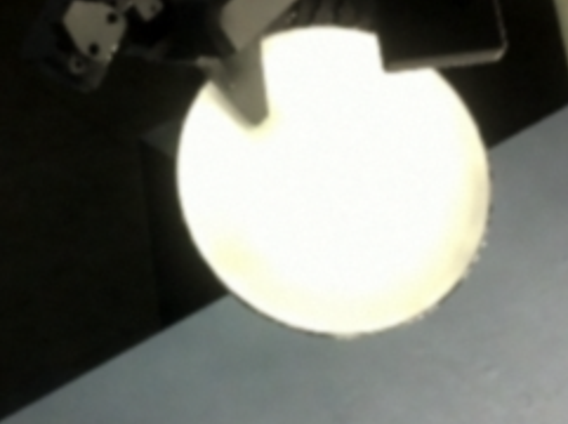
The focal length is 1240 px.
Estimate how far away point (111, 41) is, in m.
0.613
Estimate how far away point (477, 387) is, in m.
0.911
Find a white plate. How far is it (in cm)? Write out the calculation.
Location: (347, 182)
Edge pixels: (191, 102), (473, 264)
Size in pixels = √((473 - 191)² + (264 - 102)²) = 325 px
Physical size ≈ 18.0 cm
Depth = focal length × physical size / size in pixels = 1240 × 18.0 / 325 = 68.7 cm
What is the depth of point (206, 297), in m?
1.259
